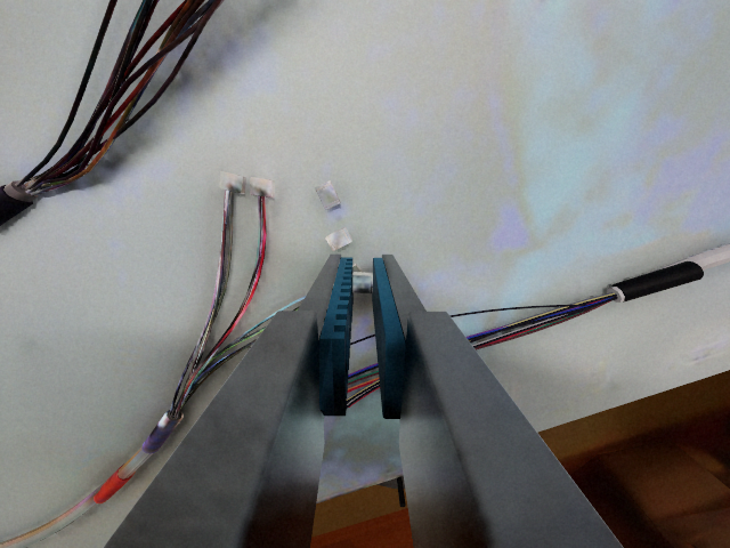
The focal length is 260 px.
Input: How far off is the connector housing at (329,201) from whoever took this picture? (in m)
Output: 0.099
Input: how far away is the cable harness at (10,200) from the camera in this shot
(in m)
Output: 0.095
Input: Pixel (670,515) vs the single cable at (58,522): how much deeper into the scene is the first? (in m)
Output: 0.806
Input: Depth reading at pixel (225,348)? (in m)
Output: 0.119
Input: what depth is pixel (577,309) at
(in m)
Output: 0.112
